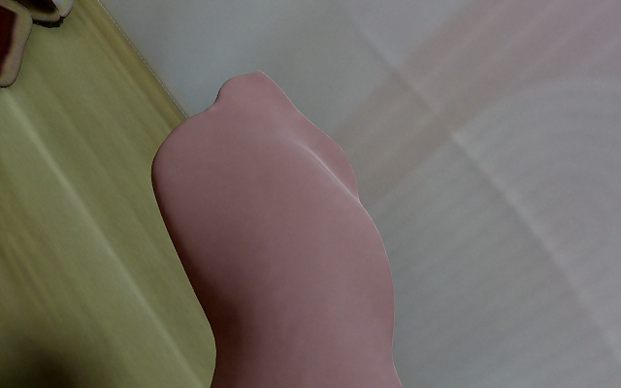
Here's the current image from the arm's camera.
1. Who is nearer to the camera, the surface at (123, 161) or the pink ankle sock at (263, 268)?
The pink ankle sock at (263, 268).
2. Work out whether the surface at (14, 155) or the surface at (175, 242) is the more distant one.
The surface at (14, 155).
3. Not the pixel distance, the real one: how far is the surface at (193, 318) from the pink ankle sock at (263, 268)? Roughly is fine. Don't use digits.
Nineteen centimetres.
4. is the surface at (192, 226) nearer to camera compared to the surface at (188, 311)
Yes.
